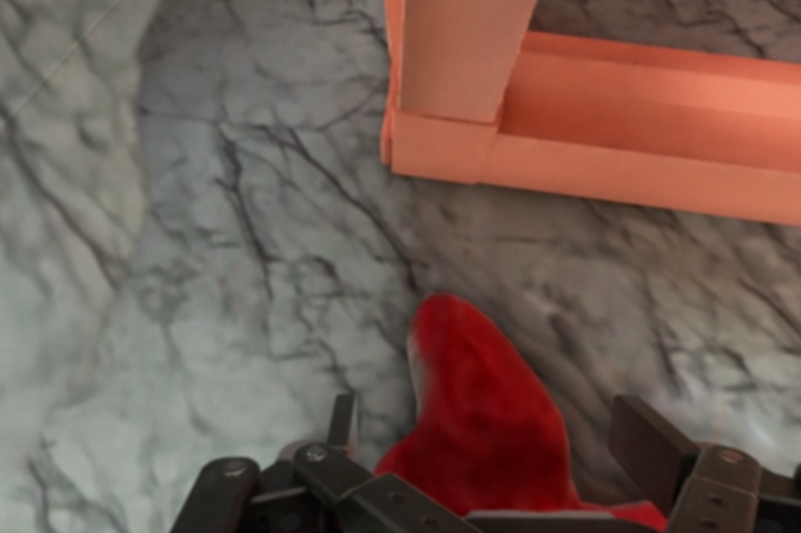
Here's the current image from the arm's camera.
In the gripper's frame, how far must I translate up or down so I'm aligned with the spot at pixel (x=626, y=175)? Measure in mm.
82mm up
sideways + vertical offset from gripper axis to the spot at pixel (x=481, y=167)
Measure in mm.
7mm right, 85mm up
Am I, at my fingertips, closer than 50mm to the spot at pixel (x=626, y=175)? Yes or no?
no
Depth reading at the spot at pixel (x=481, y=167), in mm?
194mm
